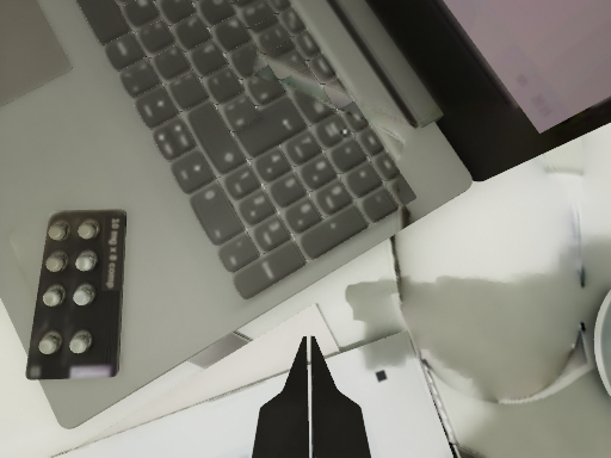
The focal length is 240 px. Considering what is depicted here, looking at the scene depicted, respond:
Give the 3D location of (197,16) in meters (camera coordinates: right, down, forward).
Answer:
(-0.062, -0.123, 0.141)

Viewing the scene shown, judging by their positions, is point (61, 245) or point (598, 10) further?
point (61, 245)

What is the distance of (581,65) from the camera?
0.291 ft

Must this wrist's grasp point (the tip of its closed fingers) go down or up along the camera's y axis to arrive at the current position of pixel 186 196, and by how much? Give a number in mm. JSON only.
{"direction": "up", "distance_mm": 62}

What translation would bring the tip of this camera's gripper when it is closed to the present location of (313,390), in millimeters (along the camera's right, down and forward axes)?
(1, 1, -33)

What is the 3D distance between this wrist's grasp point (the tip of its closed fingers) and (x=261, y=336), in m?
0.049

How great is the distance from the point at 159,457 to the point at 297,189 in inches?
6.36

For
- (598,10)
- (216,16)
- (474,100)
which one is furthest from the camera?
(216,16)

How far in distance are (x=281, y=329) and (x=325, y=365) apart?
0.065m

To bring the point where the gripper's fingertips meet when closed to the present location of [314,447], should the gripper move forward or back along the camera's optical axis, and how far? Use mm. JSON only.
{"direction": "back", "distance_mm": 47}

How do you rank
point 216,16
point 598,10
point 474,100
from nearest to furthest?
point 598,10
point 474,100
point 216,16

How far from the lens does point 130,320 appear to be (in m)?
0.125

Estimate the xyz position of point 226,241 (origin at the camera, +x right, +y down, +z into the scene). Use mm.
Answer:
(-42, 7, 128)

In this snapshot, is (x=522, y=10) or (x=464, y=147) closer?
(x=522, y=10)

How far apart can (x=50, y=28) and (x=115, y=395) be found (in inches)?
8.12

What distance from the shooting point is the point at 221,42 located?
13.9 centimetres

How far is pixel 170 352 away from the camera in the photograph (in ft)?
0.404

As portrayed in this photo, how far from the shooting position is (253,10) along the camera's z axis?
141mm

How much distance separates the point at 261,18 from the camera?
0.141m

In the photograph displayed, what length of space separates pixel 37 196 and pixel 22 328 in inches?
2.70

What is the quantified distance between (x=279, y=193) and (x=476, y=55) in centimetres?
11.2

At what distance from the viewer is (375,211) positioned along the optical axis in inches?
5.10

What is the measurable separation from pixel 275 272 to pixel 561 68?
14.5 cm

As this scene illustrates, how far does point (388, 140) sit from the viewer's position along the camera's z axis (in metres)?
0.135

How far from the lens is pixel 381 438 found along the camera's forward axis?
13.0 centimetres

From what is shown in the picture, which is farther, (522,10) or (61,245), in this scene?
(61,245)

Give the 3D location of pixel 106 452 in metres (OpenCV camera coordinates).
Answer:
(-0.107, 0.120, 0.131)
